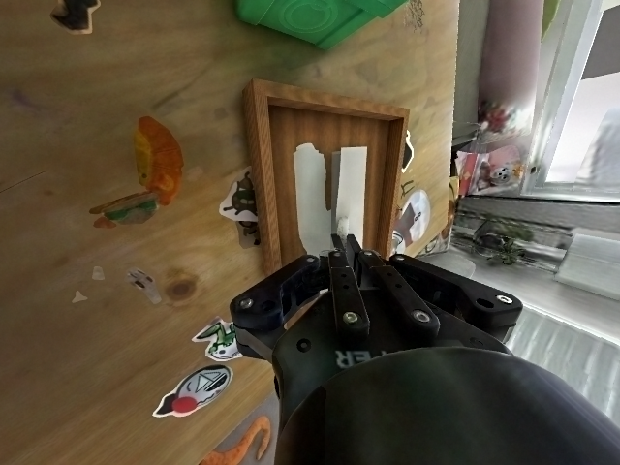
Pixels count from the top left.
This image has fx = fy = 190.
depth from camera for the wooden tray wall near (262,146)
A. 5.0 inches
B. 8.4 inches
A.
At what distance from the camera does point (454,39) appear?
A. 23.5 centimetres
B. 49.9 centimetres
A.
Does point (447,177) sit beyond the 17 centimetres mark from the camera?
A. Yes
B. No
A.
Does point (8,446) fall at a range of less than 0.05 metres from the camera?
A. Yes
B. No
B.
